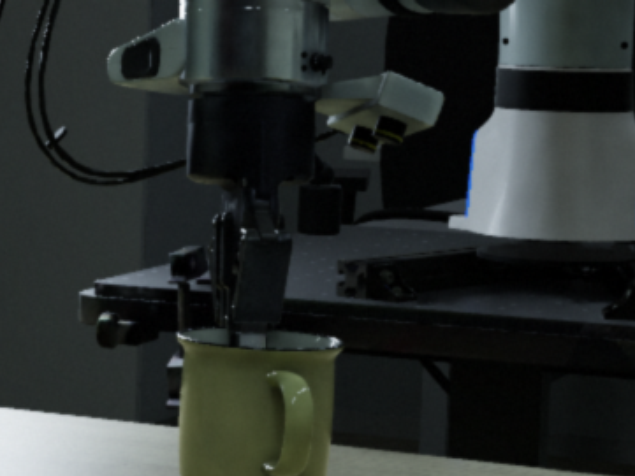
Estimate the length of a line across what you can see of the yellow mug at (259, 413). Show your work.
Physical span ≈ 8.6 cm
Endpoints: (179, 411), (332, 415)
Span in the image = √((332 - 179)² + (415 - 411)²) = 153 px
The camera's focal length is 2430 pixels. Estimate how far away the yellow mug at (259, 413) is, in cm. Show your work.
Distance from the camera = focal length · physical span / span in the image = 2430 · 8.6 / 153 = 136.6 cm
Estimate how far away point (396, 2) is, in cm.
144.0
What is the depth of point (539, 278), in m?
2.15
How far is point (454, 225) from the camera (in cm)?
205.9
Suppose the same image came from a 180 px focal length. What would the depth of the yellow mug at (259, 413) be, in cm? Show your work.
Distance from the camera = focal length · physical span / span in the image = 180 · 8.6 / 153 = 10.1 cm
